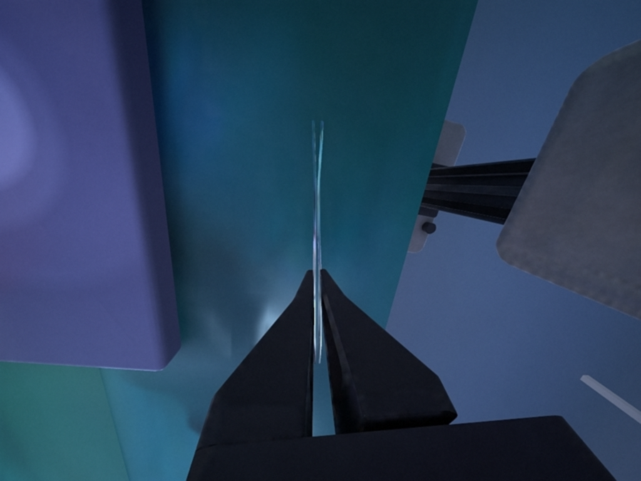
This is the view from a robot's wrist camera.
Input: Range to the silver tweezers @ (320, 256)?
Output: Somewhere near 10.7 cm.
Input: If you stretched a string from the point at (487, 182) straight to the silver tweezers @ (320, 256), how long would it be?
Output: About 39.9 cm apart.
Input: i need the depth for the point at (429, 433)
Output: Its depth is about 3.5 cm.
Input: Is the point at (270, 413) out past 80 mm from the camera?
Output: No.
